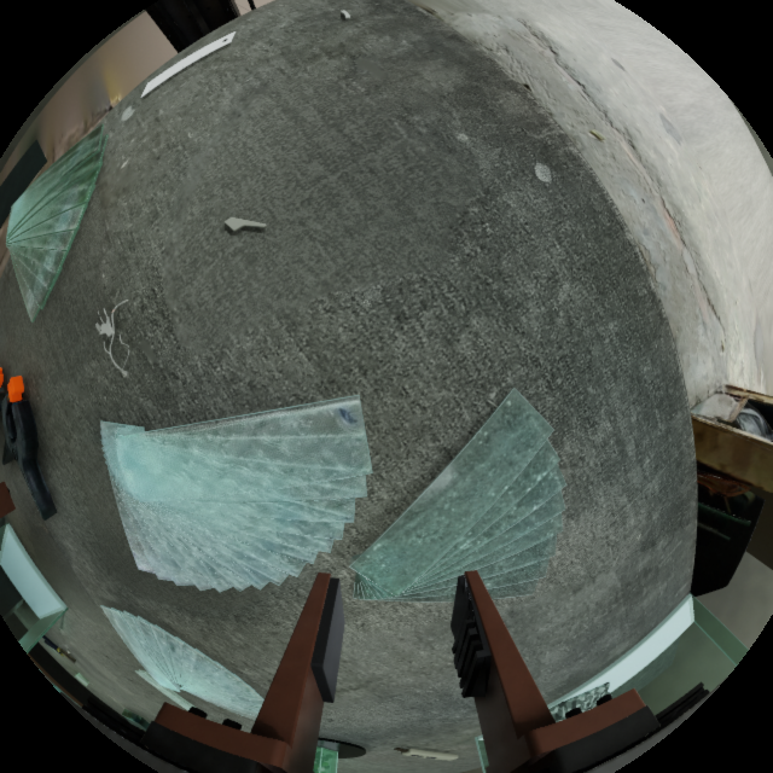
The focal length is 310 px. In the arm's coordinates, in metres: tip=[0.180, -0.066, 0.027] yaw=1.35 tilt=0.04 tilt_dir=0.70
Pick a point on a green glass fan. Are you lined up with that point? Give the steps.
Green glass fan: at (484, 522)
Going straight down, the gripper lands at: (387, 485)
Error right in the picture ~ 0.059 m
Error up in the picture ~ -0.022 m
Picture right, in the arm's axes = (cos(yaw), sin(yaw)) = (cos(1.35), sin(1.35)) = (0.219, 0.976)
Picture up, in the arm's axes = (-sin(yaw), cos(yaw)) = (-0.976, 0.219)
Move = error right * picture right + error up * picture up = 0.059 * (0.219, 0.976) + (-0.022) * (-0.976, 0.219) = (0.034, 0.053) m
Target = tip + move = (0.180, -0.066) + (0.034, 0.053) = (0.214, -0.013) m
Length of the move = sqrt(0.034**2 + 0.053**2) = 0.063 m
Lined up (within 0.02 m)? 0.063 >= 0.02, so no
